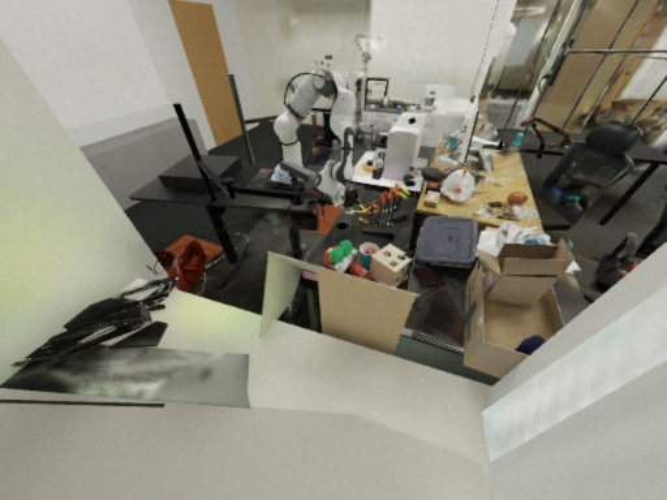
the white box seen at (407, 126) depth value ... 208.2 centimeters
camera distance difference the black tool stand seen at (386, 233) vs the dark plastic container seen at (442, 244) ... 22.1 centimeters
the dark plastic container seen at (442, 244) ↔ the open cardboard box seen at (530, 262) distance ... 50.1 centimeters
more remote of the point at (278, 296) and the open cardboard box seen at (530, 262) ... the point at (278, 296)
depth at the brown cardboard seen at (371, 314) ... 85.4 centimeters
